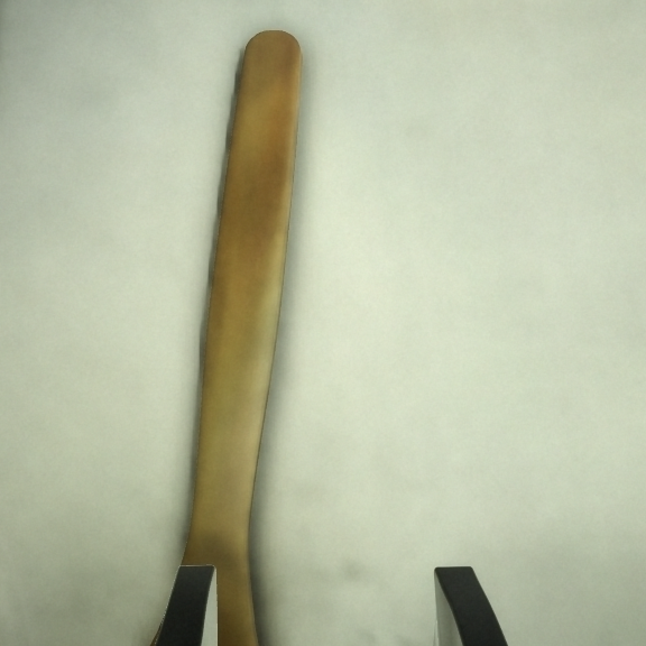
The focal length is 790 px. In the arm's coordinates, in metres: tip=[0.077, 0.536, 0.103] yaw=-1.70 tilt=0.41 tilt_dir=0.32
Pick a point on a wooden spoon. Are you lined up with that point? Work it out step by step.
Wooden spoon: pixel (221, 454)
Spot straight below the gripper: (374, 560)
Gap right in the image ≈ -0.049 m
Gap up in the image ≈ 0.033 m
Image right, in the arm's axes = (cos(yaw), sin(yaw)) = (cos(-1.70), sin(-1.70)) = (-0.129, -0.992)
Image up, in the arm's axes = (-sin(yaw), cos(yaw)) = (0.992, -0.129)
Move = gap right * image right + gap up * image up = -0.049 * (-0.129, -0.992) + 0.033 * (0.992, -0.129) = (0.039, 0.044) m
Goal = tip + move = (0.077, 0.536) + (0.039, 0.044) = (0.116, 0.580) m
Distance to move = sqrt(0.039^2 + 0.044^2) = 0.059 m
Lined up (within 0.02 m)? 0.059 >= 0.02, so no
